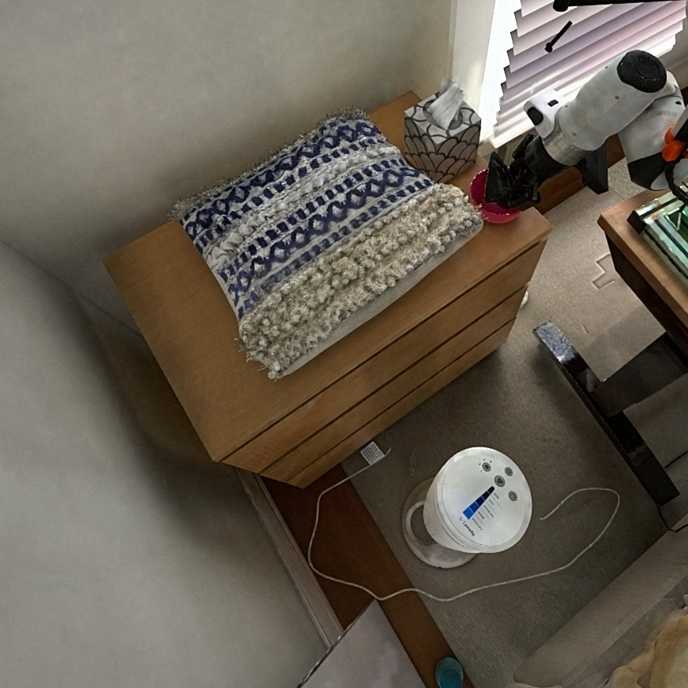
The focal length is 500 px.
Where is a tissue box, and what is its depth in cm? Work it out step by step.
Position in the image: (432, 155)
Edges: (422, 101), (463, 170)
Size in the image = sqrt((463 - 422)^2 + (170 - 101)^2) = 80 px
Actual size: about 16.6 cm
Depth = focal length * actual size / size in the image = 500 * 16.6 / 80 = 103.8 cm
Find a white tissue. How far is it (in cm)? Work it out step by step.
Position in the image: (448, 89)
Edges: (438, 124), (457, 82)
Size in the image = sqrt((457 - 438)^2 + (124 - 82)^2) = 46 px
Actual size: about 8.4 cm
Depth = focal length * actual size / size in the image = 500 * 8.4 / 46 = 91.3 cm
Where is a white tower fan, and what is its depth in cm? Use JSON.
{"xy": [477, 483], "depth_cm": 61.2}
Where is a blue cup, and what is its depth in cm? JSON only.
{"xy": [450, 667], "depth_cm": 127.5}
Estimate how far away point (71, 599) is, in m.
0.528
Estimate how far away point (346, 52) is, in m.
1.039
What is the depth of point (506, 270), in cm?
104.6
